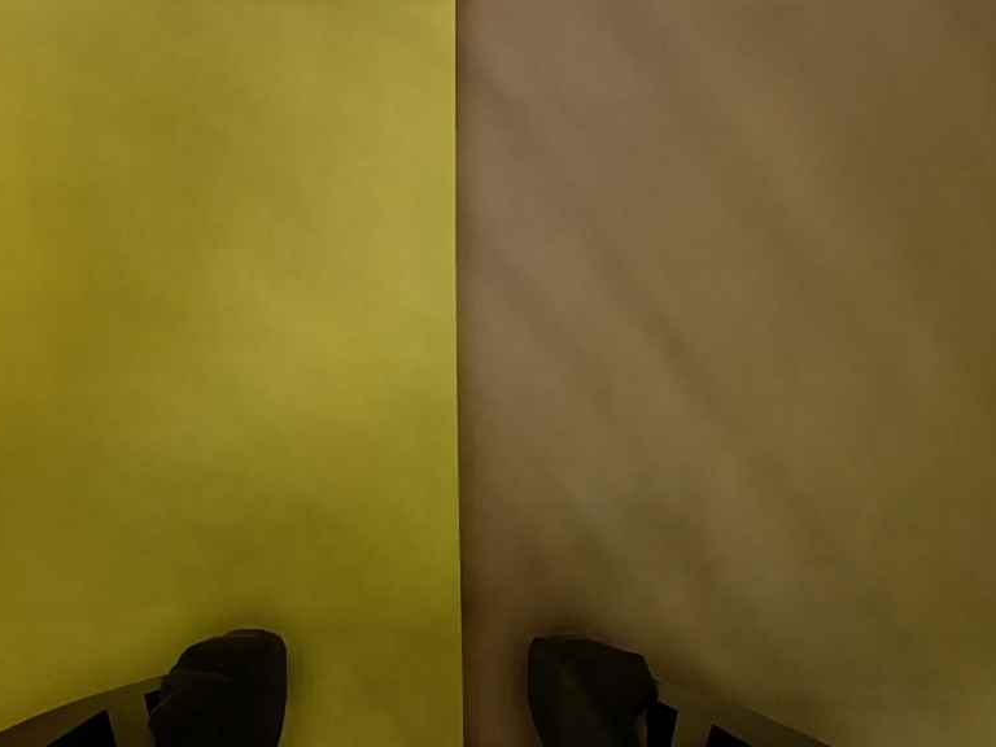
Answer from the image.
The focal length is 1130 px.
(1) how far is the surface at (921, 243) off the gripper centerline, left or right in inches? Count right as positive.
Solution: 2.1
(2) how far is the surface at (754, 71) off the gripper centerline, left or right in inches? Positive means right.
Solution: 1.4
